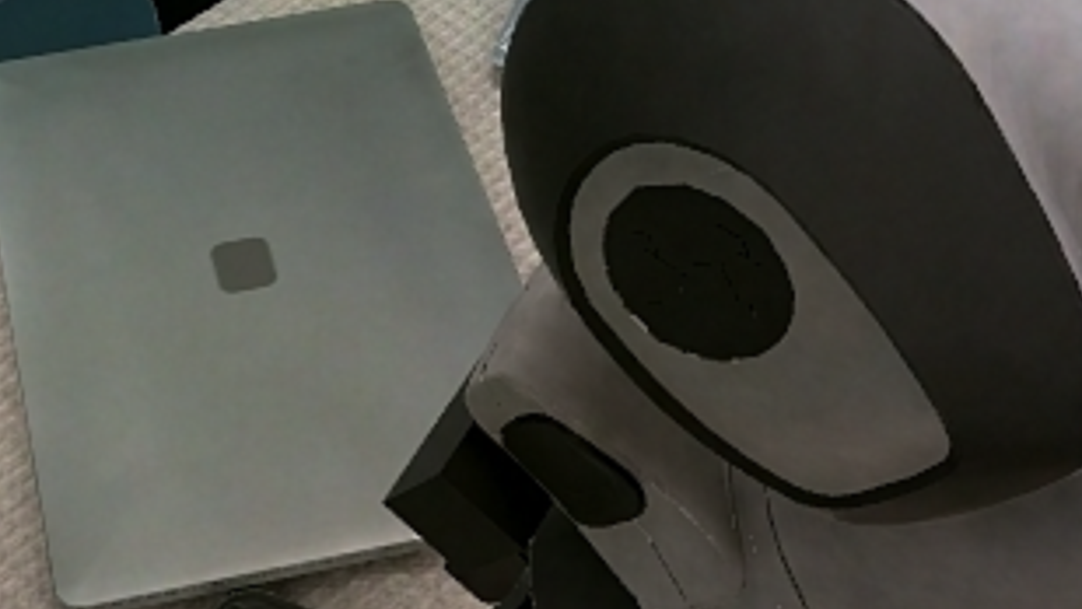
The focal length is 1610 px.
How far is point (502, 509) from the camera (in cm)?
34.1
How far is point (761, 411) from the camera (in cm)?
25.8
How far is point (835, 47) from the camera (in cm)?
21.9
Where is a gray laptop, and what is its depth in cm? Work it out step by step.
Pixel: (173, 285)
Endpoints: (14, 344), (513, 263)
Span in pixels = √((513 − 14)² + (344 − 263)²) = 506 px
Real span ≈ 21.2 cm
Distance = focal length × real span ÷ span in pixels = 1610 × 21.2 ÷ 506 = 67.5 cm
